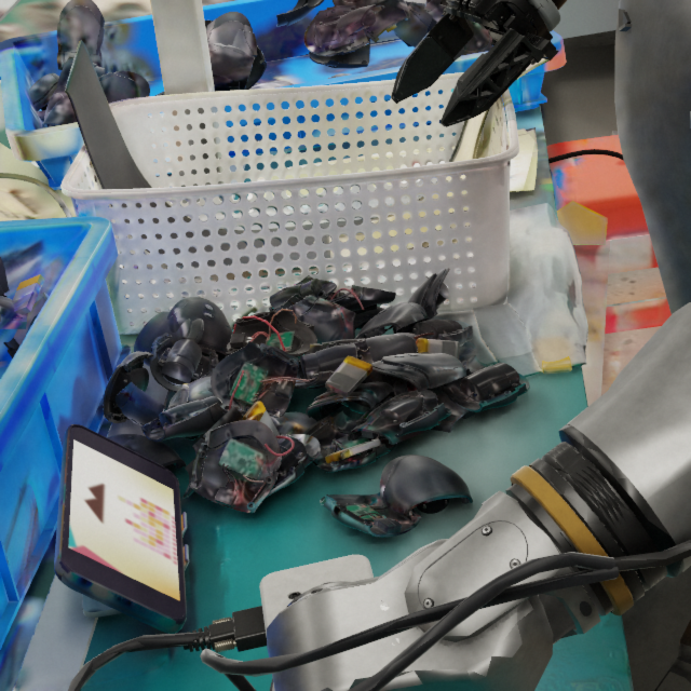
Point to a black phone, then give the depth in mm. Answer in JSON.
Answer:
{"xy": [129, 520], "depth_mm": 1013}

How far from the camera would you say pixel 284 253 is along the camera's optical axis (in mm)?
1325

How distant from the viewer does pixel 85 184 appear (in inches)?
54.25

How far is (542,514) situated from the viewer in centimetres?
60.7

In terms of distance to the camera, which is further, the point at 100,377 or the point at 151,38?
the point at 151,38

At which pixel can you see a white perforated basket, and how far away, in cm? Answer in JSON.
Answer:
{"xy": [474, 228], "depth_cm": 131.5}

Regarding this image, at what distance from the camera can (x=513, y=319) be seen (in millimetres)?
1321

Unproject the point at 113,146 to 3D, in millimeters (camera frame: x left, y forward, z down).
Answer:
(197, 1468, -169)

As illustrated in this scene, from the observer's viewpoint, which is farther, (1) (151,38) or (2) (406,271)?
(1) (151,38)

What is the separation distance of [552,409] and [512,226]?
32.9 cm

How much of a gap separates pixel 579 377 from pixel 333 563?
0.512 meters

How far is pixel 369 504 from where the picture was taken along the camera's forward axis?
1.090 meters

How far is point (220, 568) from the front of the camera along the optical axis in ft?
3.431

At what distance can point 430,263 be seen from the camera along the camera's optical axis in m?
1.328

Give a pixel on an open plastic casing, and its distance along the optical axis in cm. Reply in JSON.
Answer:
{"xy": [219, 470], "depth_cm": 110.6}

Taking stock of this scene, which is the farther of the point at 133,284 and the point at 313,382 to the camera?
the point at 133,284

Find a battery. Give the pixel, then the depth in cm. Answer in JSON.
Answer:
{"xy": [351, 381], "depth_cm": 115.5}

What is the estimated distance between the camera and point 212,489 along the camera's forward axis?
1097 mm

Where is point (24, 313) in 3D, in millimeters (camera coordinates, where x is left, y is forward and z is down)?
(233, 1255, -23)

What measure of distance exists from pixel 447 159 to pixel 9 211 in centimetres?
44.2

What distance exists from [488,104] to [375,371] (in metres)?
0.201
